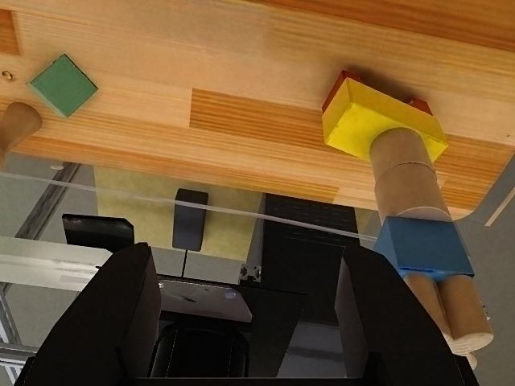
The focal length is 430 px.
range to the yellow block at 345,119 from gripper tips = 12.3 cm
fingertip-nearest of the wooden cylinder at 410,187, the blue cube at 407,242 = the blue cube
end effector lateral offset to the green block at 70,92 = left 11.7 cm
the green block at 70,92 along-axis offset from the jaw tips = 17.0 cm
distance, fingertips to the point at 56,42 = 21.6 cm
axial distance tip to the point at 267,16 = 16.9 cm
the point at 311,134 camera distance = 29.9 cm
